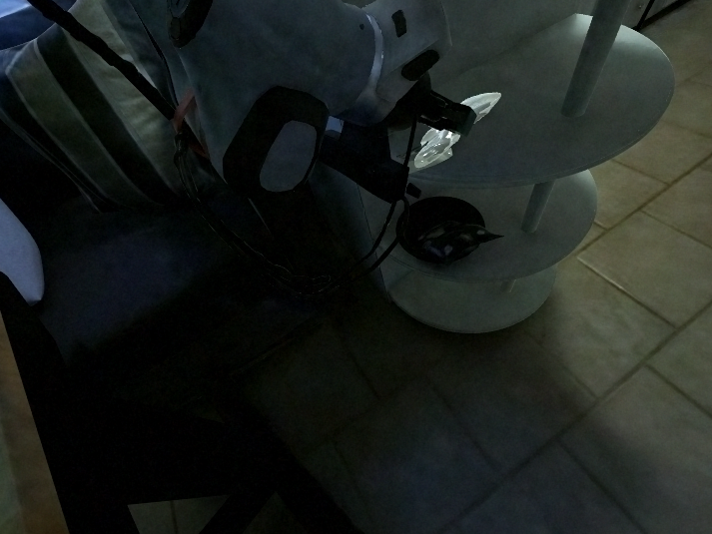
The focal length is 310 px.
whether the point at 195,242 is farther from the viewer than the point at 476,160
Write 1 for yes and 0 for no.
1
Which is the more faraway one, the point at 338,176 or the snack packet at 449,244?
The point at 338,176
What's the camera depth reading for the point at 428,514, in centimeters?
70.9 cm
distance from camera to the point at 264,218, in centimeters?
67.6 cm
